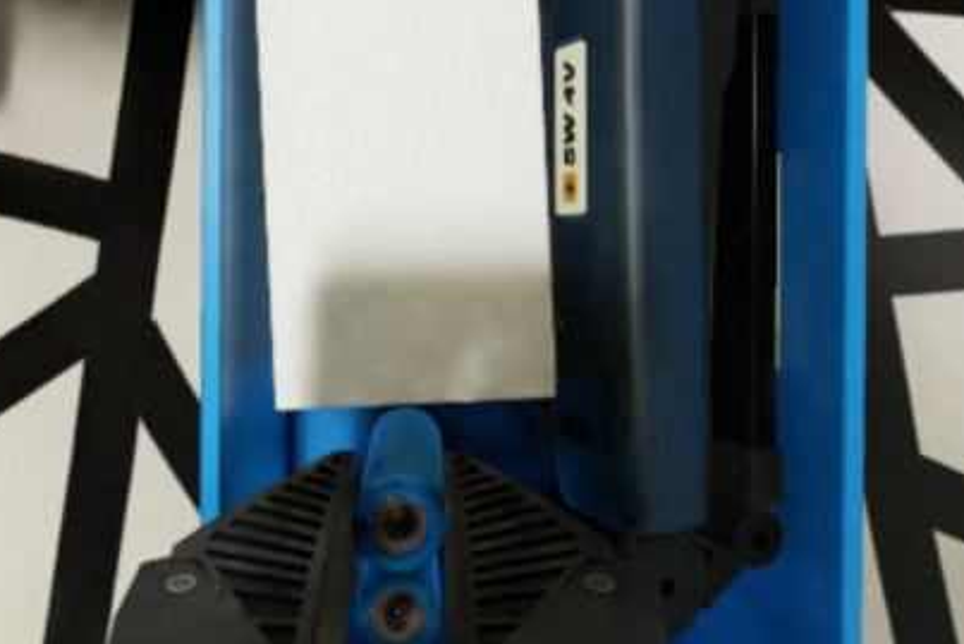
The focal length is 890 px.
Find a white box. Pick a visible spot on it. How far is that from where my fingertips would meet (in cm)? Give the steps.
Where the fingertips would meet: at (399, 517), depth ≈ 17.9 cm
White box: at (426, 137), depth ≈ 18.2 cm
Ahead = object depth - fingertip depth = 18.2 - 17.9 = 0.3 cm
Right of the fingertips ≈ 0.5 cm
Down from the fingertips ≈ -7.7 cm
Total distance = √(ahead² + right² + down²) = √(0.3² + 0.5² + (-7.7)²) = 7.7 cm
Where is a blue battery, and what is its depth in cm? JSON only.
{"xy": [412, 513], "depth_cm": 17.1}
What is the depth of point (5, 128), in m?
0.26
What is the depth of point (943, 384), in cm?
26.0
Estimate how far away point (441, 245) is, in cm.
18.2
